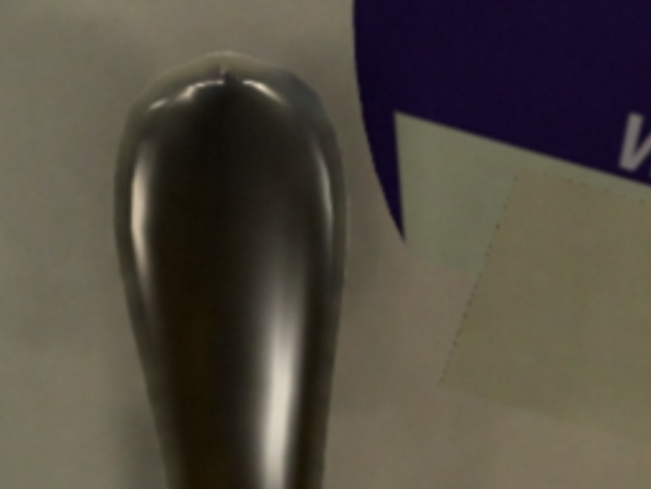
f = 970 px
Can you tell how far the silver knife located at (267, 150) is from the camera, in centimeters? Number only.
6.5

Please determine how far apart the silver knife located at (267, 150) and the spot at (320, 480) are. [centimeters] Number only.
3.0

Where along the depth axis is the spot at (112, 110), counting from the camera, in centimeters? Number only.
9.7

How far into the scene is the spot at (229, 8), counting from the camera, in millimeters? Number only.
93

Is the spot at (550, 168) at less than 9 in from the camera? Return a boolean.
True

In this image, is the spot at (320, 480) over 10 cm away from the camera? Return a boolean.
False

